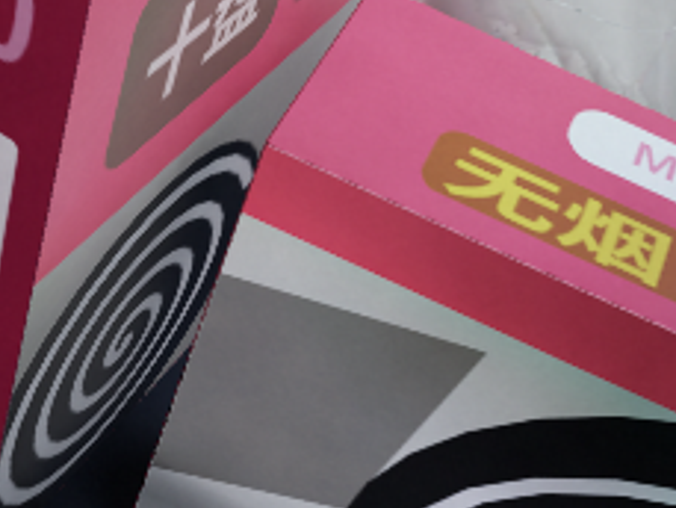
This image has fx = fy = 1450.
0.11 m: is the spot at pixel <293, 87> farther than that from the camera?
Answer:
Yes.
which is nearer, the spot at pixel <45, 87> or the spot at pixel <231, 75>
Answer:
spot at pixel <45, 87>
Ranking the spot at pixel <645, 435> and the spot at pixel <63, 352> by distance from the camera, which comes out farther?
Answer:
spot at pixel <63, 352>
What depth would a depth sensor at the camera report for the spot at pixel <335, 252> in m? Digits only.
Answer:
0.174
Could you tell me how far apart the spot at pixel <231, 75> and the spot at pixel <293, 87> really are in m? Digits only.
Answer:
0.035
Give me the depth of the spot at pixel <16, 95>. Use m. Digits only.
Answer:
0.161
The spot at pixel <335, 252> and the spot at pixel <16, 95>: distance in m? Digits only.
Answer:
0.041
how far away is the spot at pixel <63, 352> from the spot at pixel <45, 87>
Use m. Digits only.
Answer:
0.060
